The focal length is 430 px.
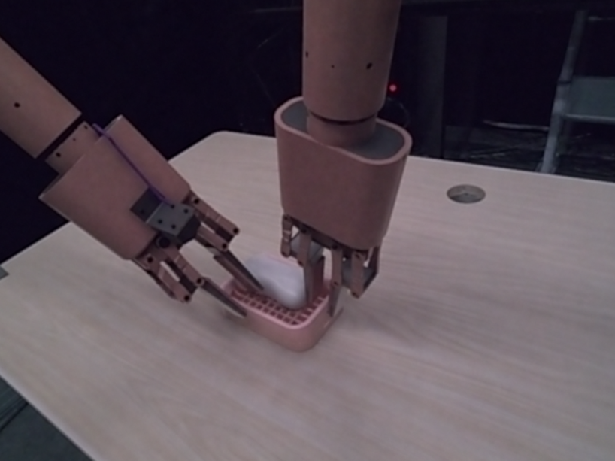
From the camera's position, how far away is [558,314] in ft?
1.388

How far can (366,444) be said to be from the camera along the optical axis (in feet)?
1.118

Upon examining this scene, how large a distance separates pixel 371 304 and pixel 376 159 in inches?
9.55

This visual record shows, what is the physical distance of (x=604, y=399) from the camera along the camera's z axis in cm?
35.0

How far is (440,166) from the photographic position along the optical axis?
0.681 m

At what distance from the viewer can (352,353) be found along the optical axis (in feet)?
1.360

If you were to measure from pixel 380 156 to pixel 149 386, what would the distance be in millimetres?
316

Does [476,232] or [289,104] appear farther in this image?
[476,232]

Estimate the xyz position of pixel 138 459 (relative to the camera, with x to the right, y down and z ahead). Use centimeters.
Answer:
(-14.2, 19.2, 35.1)

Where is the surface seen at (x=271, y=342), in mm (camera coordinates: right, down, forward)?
(-37, 114, 437)

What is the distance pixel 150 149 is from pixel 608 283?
0.454 m

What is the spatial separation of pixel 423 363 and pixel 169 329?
26.9 centimetres

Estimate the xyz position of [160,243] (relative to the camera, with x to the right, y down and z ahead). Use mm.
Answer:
(-123, 11, 354)

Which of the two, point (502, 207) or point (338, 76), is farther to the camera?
point (502, 207)

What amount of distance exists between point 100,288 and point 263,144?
429mm

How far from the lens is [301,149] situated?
0.277m

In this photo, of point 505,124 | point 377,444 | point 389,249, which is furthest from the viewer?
point 505,124

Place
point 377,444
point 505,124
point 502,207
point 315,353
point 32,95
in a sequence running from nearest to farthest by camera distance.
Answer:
point 32,95
point 377,444
point 315,353
point 502,207
point 505,124

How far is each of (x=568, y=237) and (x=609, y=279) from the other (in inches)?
2.85

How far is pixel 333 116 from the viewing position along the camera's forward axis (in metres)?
0.243

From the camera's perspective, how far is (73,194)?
307 millimetres

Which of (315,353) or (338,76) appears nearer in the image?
(338,76)

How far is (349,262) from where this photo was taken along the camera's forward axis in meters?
0.371
